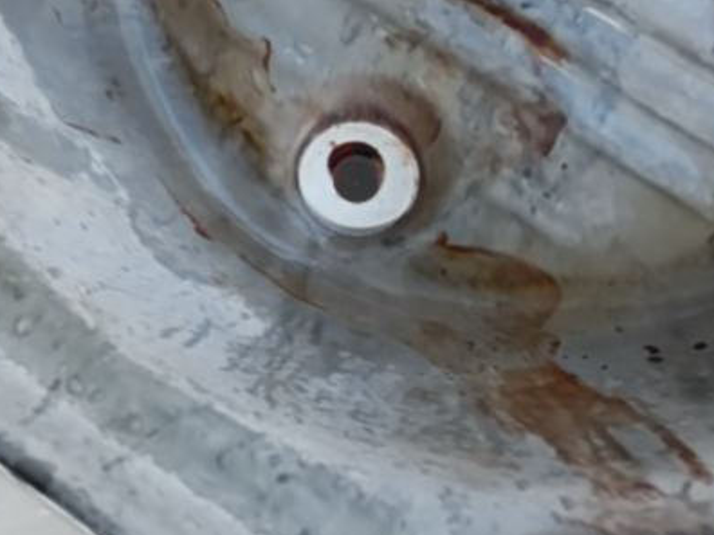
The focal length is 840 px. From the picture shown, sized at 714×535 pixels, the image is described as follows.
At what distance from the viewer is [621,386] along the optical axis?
37.5 cm

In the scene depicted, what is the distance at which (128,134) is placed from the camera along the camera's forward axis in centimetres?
42.8

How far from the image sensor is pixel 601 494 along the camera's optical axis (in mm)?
291

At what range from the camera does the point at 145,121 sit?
0.437m

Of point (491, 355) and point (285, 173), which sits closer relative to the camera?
point (491, 355)

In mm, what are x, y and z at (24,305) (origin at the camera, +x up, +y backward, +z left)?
(-14, -291, 119)

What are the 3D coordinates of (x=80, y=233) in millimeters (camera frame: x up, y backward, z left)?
(14, -339, 115)

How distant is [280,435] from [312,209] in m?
0.186

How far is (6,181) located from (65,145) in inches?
2.56

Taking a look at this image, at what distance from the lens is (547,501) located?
29.1cm

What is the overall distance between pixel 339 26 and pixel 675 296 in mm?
216

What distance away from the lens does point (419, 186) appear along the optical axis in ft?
1.512

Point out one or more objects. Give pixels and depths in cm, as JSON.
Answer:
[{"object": "white drain ring", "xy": [314, 177], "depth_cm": 45.9}]

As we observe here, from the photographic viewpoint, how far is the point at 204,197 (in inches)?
17.38

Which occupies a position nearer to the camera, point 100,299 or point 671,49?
point 100,299

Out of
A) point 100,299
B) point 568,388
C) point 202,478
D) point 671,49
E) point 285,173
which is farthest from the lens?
point 285,173

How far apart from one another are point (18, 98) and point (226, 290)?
0.421ft

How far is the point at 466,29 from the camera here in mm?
422
